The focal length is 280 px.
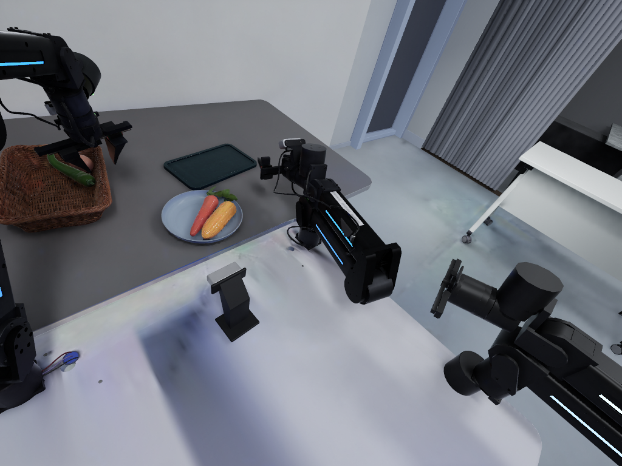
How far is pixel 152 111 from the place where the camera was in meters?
1.08

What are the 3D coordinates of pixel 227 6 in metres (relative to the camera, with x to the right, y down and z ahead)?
(-0.317, -0.860, 1.056)

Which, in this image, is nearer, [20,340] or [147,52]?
[20,340]

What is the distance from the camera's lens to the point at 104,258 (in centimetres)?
60.5

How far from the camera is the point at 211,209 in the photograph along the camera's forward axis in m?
0.74

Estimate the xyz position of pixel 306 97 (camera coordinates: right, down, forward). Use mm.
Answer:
(-26, -782, 1610)

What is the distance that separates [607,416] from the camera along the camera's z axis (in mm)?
392

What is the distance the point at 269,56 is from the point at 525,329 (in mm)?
1406

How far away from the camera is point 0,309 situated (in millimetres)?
348

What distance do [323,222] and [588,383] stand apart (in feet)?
1.63

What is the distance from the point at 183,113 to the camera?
113.0 centimetres

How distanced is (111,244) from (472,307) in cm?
74.7

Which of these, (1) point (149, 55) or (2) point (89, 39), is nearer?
(2) point (89, 39)

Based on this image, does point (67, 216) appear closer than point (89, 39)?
Yes

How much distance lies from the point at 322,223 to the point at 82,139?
506 millimetres

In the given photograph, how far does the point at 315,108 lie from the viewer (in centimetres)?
171.5

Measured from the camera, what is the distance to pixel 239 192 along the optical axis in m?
0.87
